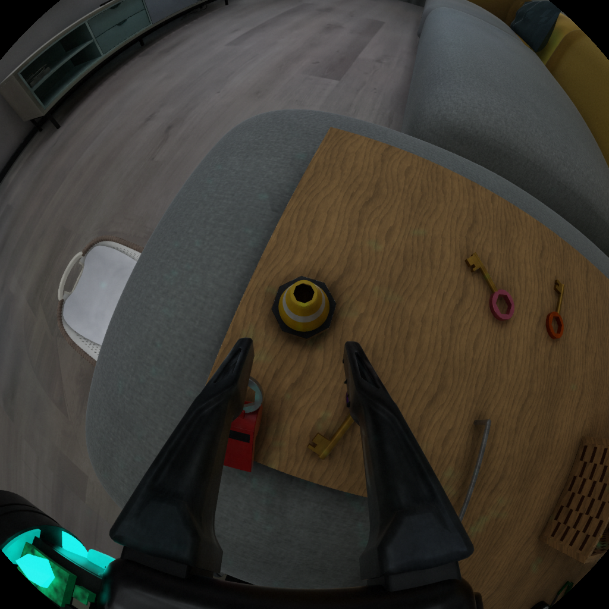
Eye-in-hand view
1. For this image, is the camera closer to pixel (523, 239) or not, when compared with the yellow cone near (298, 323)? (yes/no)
no
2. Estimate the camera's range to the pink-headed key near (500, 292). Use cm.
15.3 centimeters
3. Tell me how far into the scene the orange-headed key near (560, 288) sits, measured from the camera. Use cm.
15.5 centimeters
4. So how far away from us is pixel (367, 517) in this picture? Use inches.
5.5 inches
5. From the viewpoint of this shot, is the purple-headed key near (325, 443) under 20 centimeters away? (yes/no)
yes
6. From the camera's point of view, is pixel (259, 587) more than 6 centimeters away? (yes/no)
no
